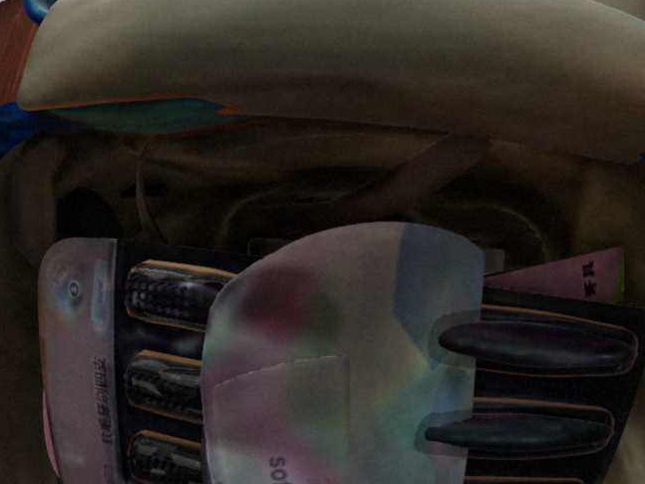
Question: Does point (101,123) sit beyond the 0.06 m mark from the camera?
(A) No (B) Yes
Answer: (B) Yes

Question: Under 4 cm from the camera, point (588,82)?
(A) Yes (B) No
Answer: (B) No

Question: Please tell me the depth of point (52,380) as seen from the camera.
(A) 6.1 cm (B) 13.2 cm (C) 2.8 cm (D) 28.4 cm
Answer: (B) 13.2 cm

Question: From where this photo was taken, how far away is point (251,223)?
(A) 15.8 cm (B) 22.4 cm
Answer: (A) 15.8 cm

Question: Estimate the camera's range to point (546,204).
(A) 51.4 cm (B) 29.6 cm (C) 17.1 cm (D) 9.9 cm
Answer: (C) 17.1 cm

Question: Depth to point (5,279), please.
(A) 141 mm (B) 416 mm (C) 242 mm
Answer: (A) 141 mm

